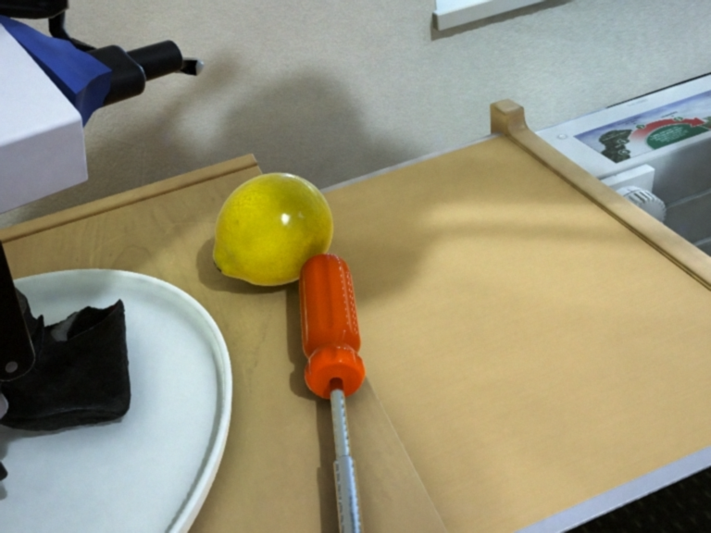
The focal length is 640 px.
**At what distance from the camera does the orange screwdriver at pixel (340, 321) appear? Use cm. Number only.**
32.4

**the yellow lemon at pixel (280, 230) further than 18 centimetres from cam
Return a boolean.**
True

**For this image, determine the depth of point (667, 489). Use cm. Number only.**
100.7

